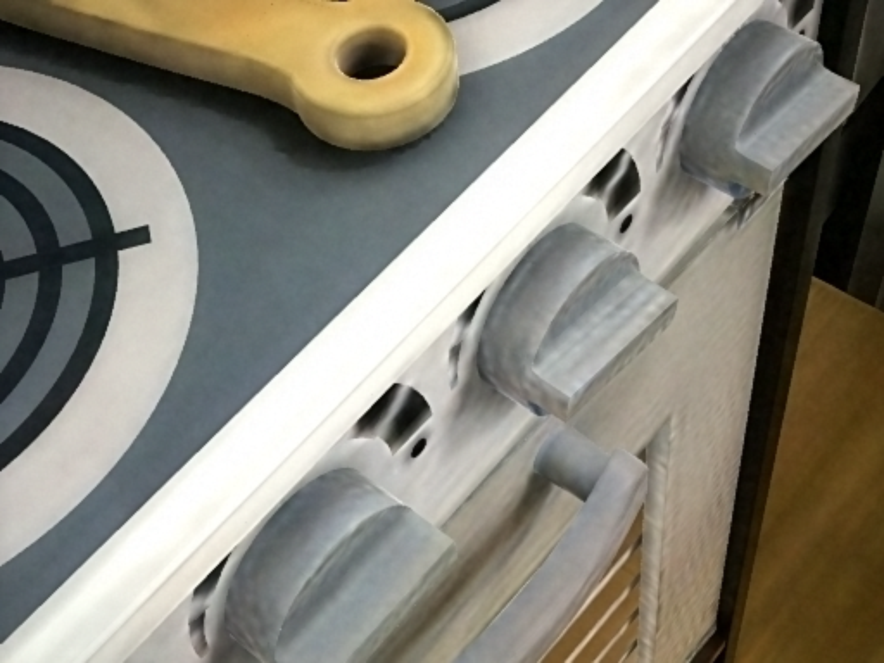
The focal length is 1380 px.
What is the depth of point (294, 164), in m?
0.237
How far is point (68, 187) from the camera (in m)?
0.239
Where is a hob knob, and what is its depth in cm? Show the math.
Pixel: (316, 599)
Opposite edges: (265, 521), (391, 631)
Size in pixels = √((391 − 265)² + (631 − 521)²) = 167 px
Real size ≈ 3.1 cm
Distance = focal length × real size ÷ size in pixels = 1380 × 3.1 ÷ 167 = 25.6 cm
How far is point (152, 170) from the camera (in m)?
0.240
